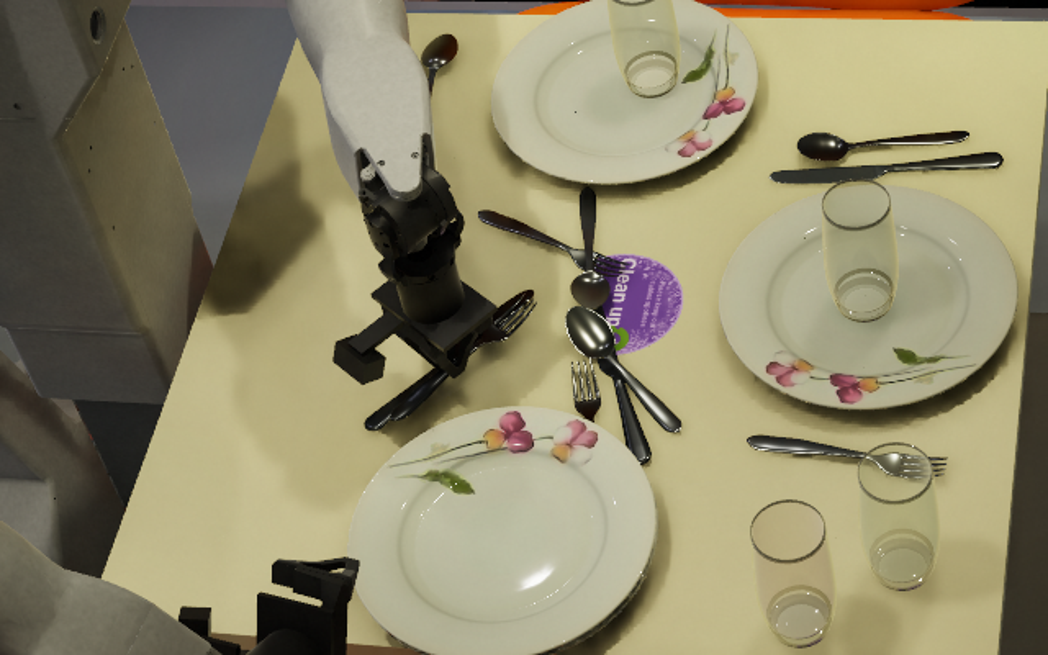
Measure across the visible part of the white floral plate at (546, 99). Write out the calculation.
True size ~ 27.2 cm
Edges: (491, 92), (756, 92)
Apparent size = 756 - 491 = 265 px
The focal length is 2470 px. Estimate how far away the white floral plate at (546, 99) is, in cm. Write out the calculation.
Depth = focal length * true size / apparent size = 2470 * 27.2 / 265 = 253.5 cm
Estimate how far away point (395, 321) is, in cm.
219.5
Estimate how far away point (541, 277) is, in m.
2.38
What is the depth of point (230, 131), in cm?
372.6
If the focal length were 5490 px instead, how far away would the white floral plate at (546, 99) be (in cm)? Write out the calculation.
Depth = focal length * true size / apparent size = 5490 * 27.2 / 265 = 563.5 cm
